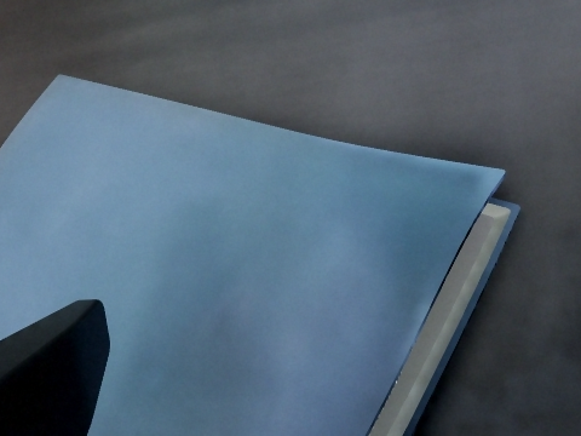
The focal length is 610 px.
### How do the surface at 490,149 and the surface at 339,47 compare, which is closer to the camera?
surface at 490,149

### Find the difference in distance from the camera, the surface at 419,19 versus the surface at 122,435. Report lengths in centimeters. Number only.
4.1

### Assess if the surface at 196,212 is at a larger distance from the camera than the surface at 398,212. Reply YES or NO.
YES.

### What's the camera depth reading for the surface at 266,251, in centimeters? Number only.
16.8

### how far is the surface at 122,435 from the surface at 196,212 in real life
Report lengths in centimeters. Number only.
6.6

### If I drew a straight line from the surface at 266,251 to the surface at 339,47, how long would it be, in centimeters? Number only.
8.8

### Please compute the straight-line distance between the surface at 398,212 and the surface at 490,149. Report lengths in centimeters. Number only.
3.8

